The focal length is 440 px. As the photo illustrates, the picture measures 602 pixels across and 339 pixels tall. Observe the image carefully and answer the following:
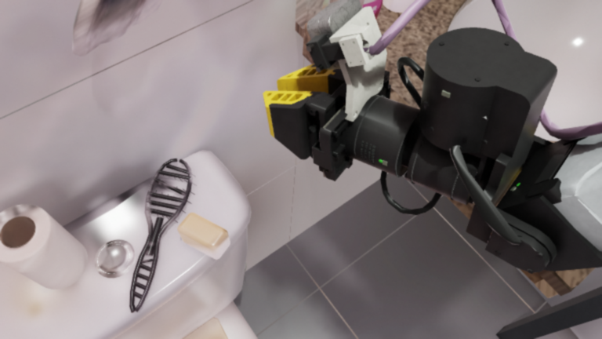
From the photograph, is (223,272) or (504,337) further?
(504,337)

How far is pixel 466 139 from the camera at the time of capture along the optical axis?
0.281 meters

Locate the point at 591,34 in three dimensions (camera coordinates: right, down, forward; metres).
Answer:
(0.503, -0.233, 0.763)

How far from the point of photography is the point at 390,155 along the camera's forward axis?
0.338m

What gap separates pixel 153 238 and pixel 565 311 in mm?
902

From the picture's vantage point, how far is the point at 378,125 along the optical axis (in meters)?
0.340

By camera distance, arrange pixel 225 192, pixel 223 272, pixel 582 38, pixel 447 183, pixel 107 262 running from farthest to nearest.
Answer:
pixel 582 38 > pixel 223 272 > pixel 225 192 > pixel 107 262 > pixel 447 183

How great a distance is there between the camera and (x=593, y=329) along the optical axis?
3.966ft

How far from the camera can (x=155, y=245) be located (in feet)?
1.916

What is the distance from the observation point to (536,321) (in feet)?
3.554

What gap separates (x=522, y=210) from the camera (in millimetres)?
277

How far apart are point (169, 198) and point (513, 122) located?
0.479m

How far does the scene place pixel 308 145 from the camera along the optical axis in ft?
1.266

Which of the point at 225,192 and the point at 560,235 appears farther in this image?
the point at 225,192

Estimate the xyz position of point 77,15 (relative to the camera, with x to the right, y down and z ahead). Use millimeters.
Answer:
(-190, -131, 374)

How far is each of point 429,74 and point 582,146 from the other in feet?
0.341

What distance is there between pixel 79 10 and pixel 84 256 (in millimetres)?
335

